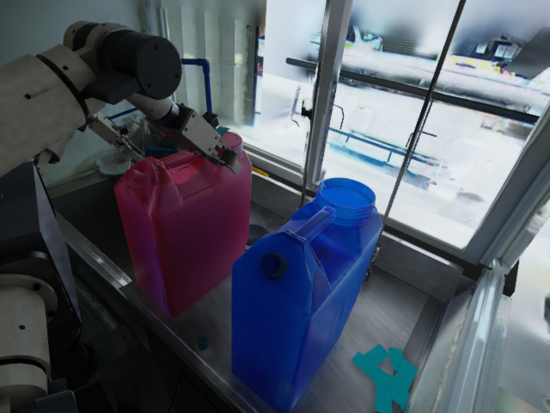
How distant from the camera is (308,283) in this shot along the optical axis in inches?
18.31

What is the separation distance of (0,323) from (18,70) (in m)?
0.371

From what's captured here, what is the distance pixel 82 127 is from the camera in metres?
1.107

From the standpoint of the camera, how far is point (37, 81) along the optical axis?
25.3cm

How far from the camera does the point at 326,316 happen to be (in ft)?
1.818

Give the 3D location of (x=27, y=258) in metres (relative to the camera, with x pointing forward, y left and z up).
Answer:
(0.490, 0.392, -0.082)

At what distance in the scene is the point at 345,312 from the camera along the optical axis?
28.13 inches

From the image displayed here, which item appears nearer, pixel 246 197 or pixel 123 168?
pixel 246 197

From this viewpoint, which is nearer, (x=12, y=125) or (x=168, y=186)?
(x=12, y=125)

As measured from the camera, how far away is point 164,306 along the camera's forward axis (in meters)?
0.807

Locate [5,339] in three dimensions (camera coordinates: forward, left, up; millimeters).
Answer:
(416, 362, -178)

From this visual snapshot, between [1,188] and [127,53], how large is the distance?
53.0cm

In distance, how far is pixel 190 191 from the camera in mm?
695

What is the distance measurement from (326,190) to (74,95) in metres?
0.498

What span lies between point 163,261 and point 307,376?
0.398m

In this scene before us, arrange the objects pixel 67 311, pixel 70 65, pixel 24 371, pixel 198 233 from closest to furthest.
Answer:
pixel 70 65
pixel 24 371
pixel 67 311
pixel 198 233

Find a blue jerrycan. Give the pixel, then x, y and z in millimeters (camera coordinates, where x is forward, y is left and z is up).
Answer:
[297, 301], at (464, -34, -142)

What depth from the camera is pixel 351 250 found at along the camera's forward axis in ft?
1.885

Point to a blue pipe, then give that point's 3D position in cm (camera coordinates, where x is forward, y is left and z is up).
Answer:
(205, 66), at (105.1, 23.5, 47.4)
